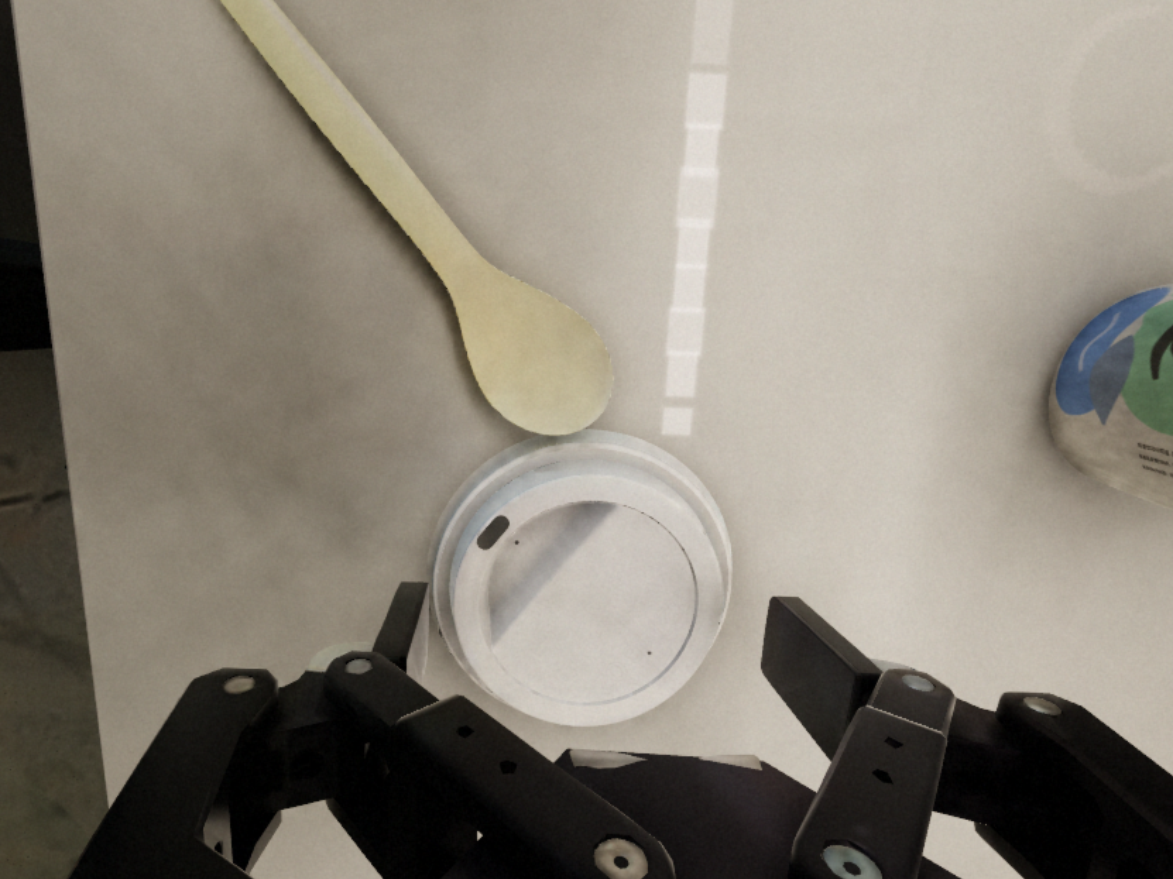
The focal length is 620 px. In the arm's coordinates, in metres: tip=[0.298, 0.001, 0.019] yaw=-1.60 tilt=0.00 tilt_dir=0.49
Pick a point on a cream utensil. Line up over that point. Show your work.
Cream utensil: pixel (555, 350)
Spot straight below the gripper: (589, 595)
Offset right in the image ≈ -0.013 m
Offset up in the image ≈ 0.066 m
Image right, in the arm's axes = (cos(yaw), sin(yaw)) = (cos(-1.60), sin(-1.60)) = (-0.029, -1.000)
Image up, in the arm's axes = (-sin(yaw), cos(yaw)) = (1.000, -0.029)
Move = offset right * image right + offset up * image up = -0.013 * (-0.029, -1.000) + 0.066 * (1.000, -0.029) = (0.066, 0.011) m
New position = tip + move = (0.298, 0.001) + (0.066, 0.011) = (0.364, 0.012) m
Distance to move = sqrt(0.066^2 + 0.011^2) = 0.067 m
Lined up already (within 0.02 m)? 0.067 >= 0.02, so no
